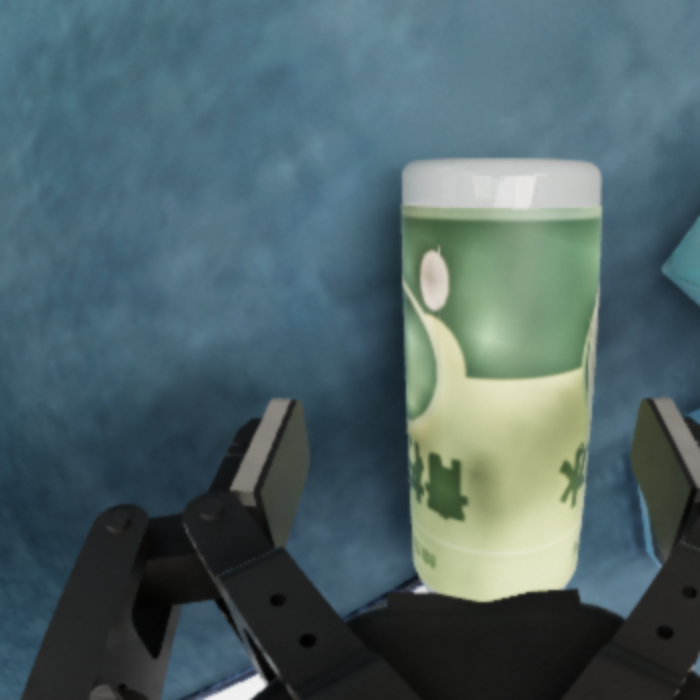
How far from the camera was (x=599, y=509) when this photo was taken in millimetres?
233

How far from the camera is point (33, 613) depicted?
0.264m

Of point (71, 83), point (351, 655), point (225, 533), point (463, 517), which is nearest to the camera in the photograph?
point (351, 655)

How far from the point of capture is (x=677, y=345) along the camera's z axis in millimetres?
211

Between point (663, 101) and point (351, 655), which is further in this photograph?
point (663, 101)

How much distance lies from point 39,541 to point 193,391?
122 mm

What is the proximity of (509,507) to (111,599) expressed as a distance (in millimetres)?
116

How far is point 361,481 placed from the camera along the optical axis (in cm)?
23.1

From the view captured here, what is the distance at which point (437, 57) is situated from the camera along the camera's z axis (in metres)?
0.185

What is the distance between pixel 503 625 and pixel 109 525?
0.239 feet

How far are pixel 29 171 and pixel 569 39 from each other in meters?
0.210

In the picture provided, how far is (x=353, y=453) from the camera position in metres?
0.228

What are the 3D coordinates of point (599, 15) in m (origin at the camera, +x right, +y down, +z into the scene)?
(0.087, -0.123, 0.176)

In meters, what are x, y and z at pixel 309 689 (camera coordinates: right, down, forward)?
(-0.007, 0.043, 0.067)

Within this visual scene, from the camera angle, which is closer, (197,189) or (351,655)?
(351,655)

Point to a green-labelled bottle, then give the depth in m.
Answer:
[529, 241], 0.142 m

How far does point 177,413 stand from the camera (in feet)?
0.742

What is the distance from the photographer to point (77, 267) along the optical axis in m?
0.211
